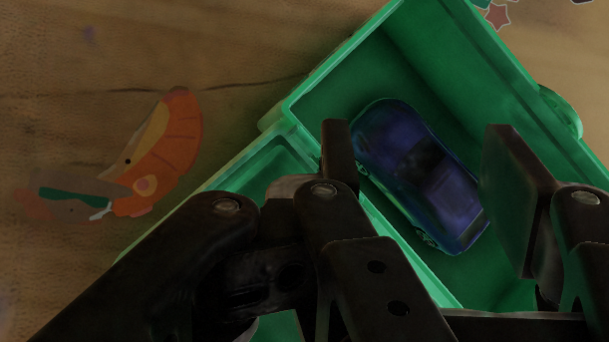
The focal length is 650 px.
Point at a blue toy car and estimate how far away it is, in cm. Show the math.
Pixel: (385, 157)
Edge pixels: (360, 111), (477, 238)
Size in pixels = √((477 − 360)² + (238 − 111)²) = 173 px
Real size ≈ 6.9 cm
Depth = focal length × real size / size in pixels = 650 × 6.9 / 173 = 25.9 cm
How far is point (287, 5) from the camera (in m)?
0.268
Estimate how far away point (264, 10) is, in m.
0.265
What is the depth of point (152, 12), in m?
0.251
